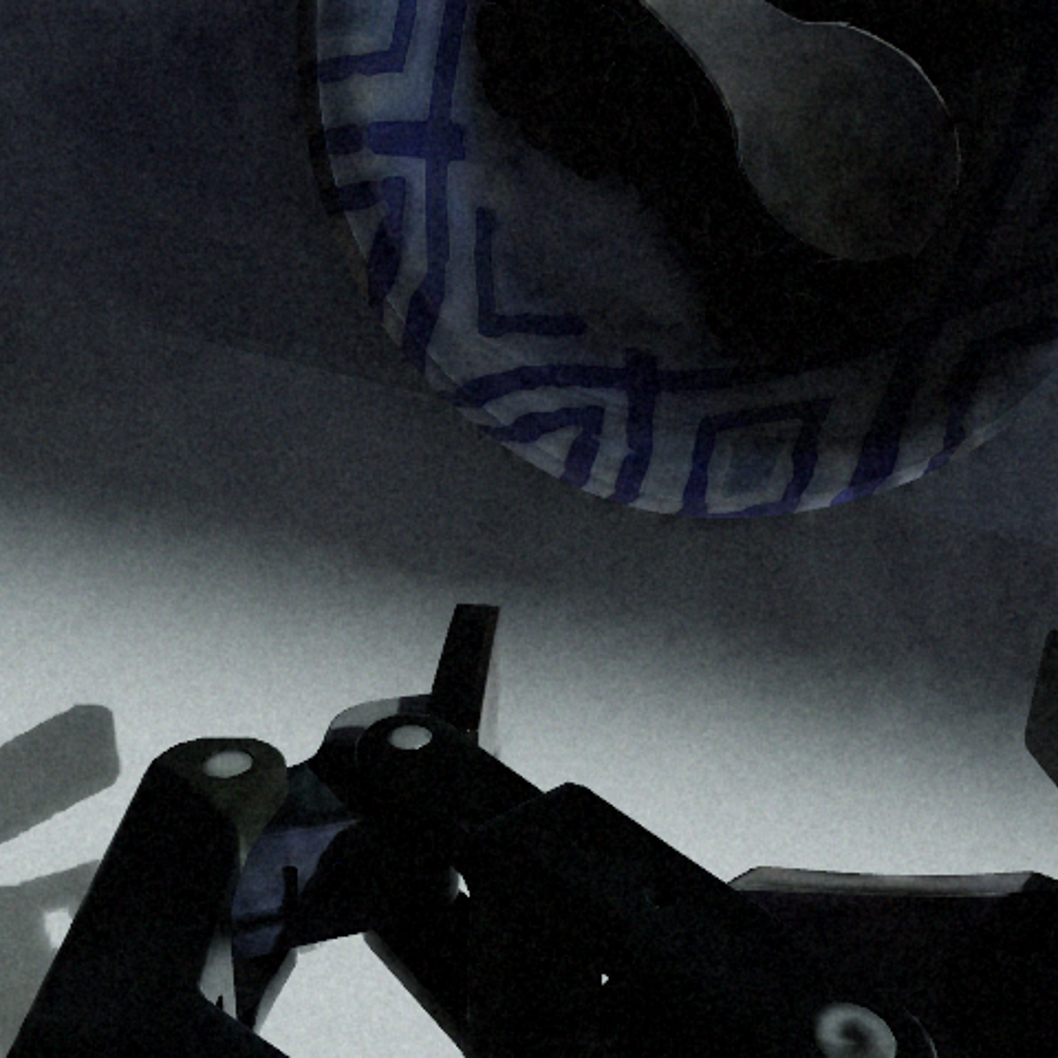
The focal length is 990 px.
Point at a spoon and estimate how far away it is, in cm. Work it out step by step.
Position in the image: (823, 100)
Edge pixels: (736, 149), (901, 50)
Size in pixels = √((901 - 736)² + (149 - 50)²) = 192 px
True size ≈ 3.4 cm
Depth = focal length · true size / size in pixels = 990 · 3.4 / 192 = 17.5 cm
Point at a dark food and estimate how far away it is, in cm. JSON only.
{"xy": [503, 27], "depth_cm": 18.3}
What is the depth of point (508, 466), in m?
0.218
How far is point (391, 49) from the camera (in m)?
0.165
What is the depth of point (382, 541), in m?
0.222
